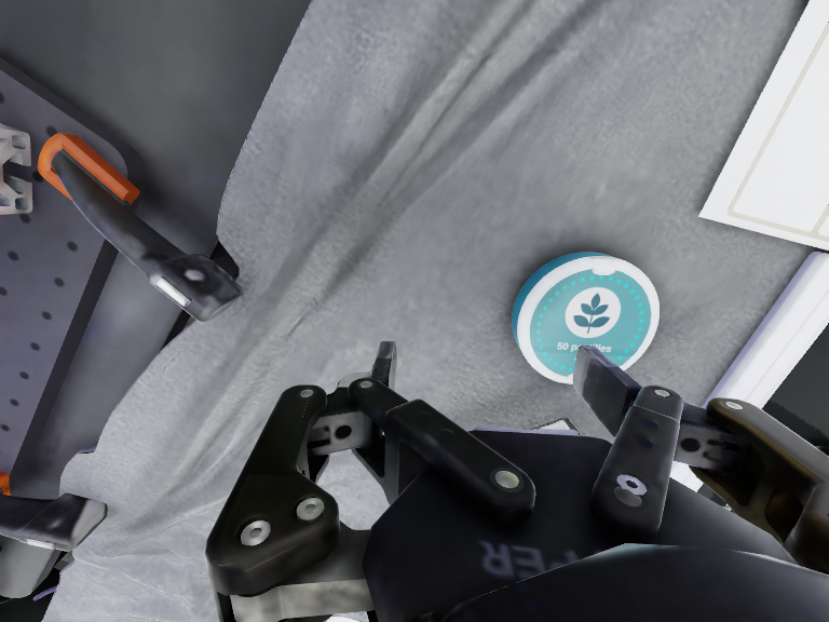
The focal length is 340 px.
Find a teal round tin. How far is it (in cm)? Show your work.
Location: (573, 291)
Edge pixels: (513, 334), (657, 295)
Span in pixels = sqrt((657 - 513)**2 + (334 - 295)**2) = 149 px
Real span ~ 7.9 cm
Distance = focal length * real span / span in pixels = 340 * 7.9 / 149 = 18.0 cm
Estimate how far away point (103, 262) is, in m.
0.19
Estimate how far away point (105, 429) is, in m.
0.22
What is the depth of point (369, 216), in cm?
18.6
